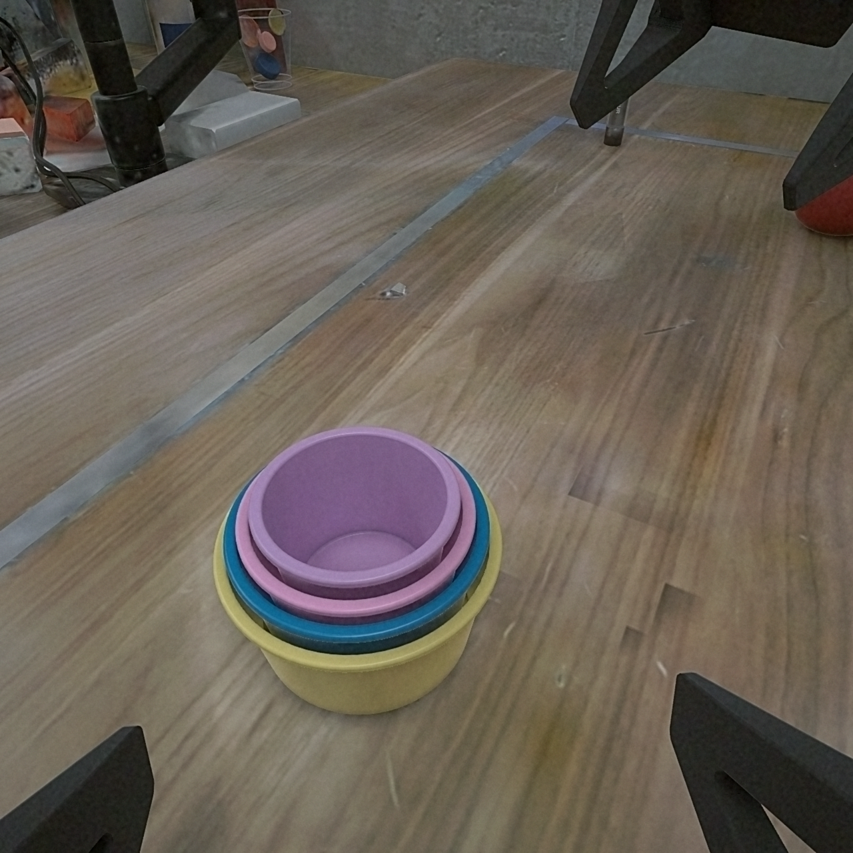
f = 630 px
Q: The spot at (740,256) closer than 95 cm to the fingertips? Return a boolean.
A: true
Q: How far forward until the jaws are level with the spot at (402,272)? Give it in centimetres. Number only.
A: 35.8
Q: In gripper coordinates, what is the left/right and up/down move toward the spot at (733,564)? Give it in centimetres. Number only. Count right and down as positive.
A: (13.1, 5.1)
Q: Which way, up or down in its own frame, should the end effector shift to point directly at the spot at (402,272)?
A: up
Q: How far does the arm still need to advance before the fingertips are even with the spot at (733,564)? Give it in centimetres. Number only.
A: 12.5
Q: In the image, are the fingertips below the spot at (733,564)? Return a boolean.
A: true
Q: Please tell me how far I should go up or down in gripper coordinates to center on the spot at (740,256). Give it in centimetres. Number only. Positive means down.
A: -4.7
